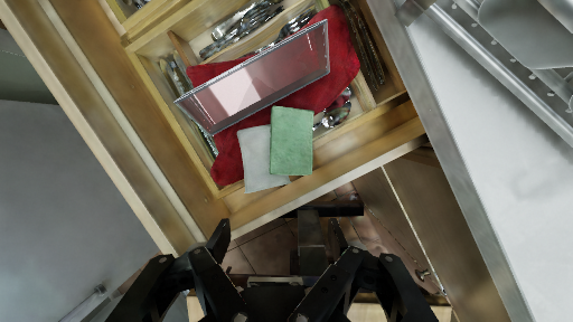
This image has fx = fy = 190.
1. What's the actual width across the clear plastic container?
Roughly 6.3 cm.
2. The green sponge at [290, 154] from the silver dish rack at [411, 15], distance?
Roughly 20.3 cm.
3. To pick up the green sponge, how wide is it across?
Roughly 6.7 cm.
4. Given the silver dish rack at [411, 15] and the green sponge, return the one farther from the camera.
The green sponge.
5. Do you think the clear plastic container or the green sponge is bigger in real life?
The clear plastic container.
